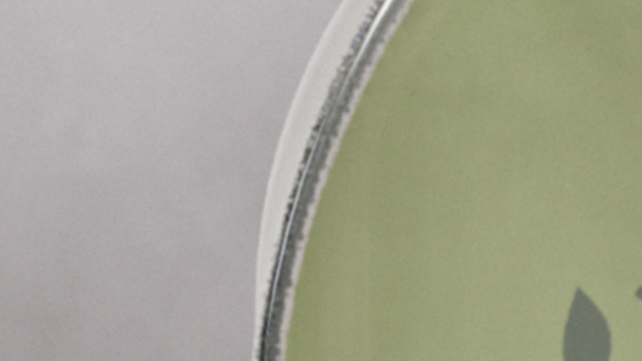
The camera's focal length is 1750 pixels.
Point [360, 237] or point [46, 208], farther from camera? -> Point [46, 208].
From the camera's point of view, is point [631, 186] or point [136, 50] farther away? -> Point [136, 50].
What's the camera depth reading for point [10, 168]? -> 286 mm.
